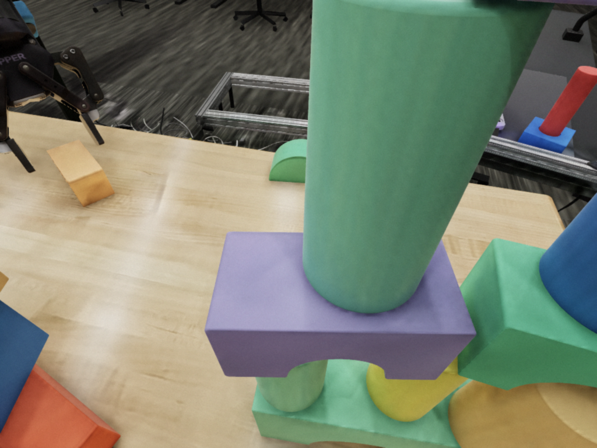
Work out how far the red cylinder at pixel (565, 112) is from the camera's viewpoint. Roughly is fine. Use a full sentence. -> The red cylinder at pixel (565, 112) has a depth from the camera of 23 in.
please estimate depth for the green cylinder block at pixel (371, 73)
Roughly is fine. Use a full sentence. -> From where the picture was taken, the green cylinder block at pixel (371, 73) is about 2 in away.
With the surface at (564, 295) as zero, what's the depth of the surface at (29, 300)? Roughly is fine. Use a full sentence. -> Depth-wise, the surface at (29, 300) exceeds the surface at (564, 295) by 8 in.
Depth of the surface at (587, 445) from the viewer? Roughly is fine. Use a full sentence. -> Looking through the camera, the surface at (587, 445) is about 4 in away.
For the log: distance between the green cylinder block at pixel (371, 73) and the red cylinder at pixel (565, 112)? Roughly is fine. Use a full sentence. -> Taking depth into account, the green cylinder block at pixel (371, 73) and the red cylinder at pixel (565, 112) are 29 in apart.
